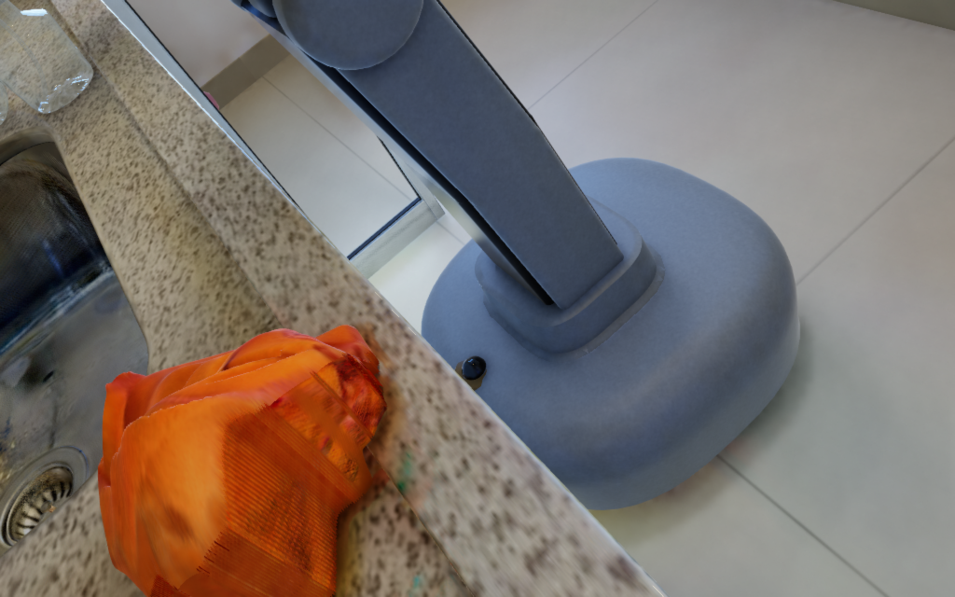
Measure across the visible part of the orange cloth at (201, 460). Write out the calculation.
Physical span ≈ 12.6 cm
Opposite edges: (100, 460), (365, 460)
Span in pixels = 365 − 100 = 265 px
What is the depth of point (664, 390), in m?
1.091
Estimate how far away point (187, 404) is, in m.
0.304
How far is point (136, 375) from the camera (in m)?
0.393
